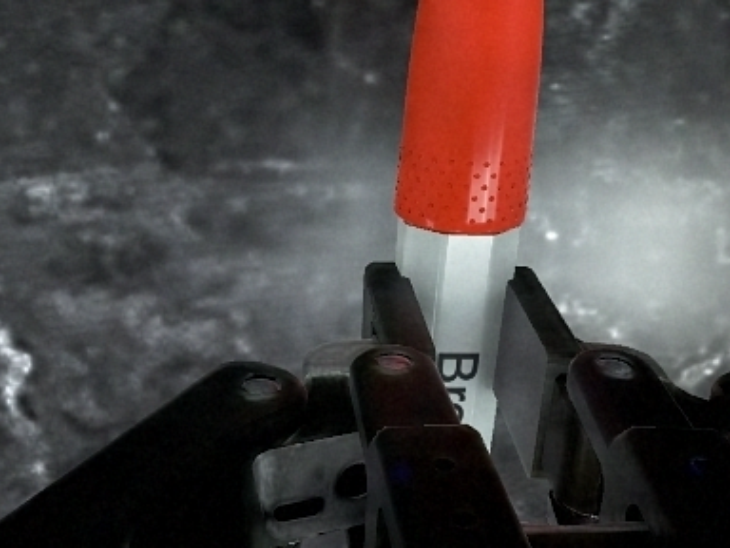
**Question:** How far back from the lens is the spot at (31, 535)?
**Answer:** 3.5 inches

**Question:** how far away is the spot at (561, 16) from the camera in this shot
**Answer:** 7.4 inches

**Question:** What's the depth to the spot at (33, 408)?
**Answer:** 8.3 inches

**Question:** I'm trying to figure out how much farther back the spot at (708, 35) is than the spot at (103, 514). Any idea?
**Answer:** 3.9 inches

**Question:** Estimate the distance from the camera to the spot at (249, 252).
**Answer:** 7.9 inches

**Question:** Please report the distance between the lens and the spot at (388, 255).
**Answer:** 8.0 inches

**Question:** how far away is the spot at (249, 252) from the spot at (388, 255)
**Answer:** 1.2 inches

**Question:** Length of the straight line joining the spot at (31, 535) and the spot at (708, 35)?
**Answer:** 6.4 inches

